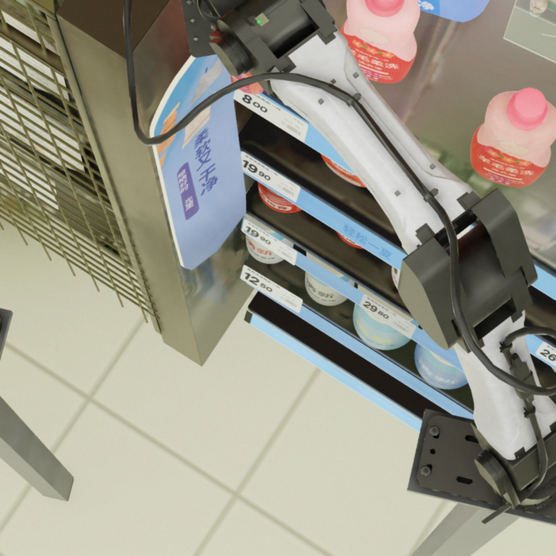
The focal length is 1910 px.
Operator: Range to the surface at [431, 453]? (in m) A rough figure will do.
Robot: 1.8
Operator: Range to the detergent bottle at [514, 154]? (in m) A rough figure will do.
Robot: 1.8
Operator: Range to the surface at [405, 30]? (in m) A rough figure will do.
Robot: 1.8
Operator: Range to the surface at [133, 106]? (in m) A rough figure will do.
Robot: 1.6
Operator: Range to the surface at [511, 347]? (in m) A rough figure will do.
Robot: 1.5
